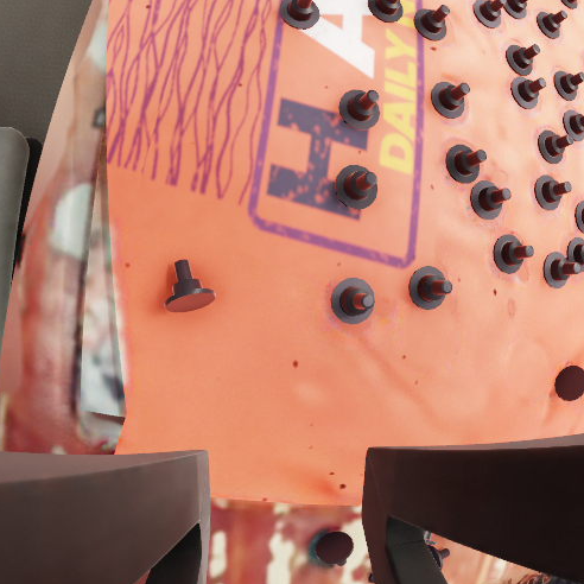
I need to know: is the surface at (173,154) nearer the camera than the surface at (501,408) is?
yep
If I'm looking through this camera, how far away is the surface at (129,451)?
About 0.13 metres.
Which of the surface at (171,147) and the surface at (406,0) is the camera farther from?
Probably the surface at (406,0).
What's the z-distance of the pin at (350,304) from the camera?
The pin at (350,304) sits about 0.14 metres away.
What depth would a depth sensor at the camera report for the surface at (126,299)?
Estimated at 0.13 metres.
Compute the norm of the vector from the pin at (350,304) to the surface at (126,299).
It's about 0.06 metres.
